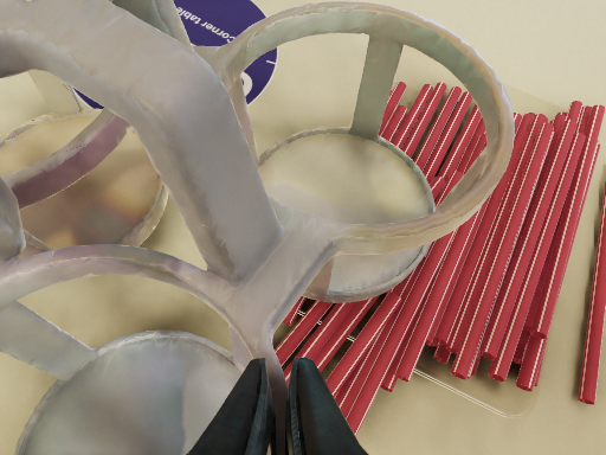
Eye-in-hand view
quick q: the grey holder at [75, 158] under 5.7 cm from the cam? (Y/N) N
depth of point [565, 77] 27.2 cm
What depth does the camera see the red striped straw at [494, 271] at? 18.3 cm
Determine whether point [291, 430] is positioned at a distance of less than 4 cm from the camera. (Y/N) N
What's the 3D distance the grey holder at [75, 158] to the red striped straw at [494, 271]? 16.1 cm
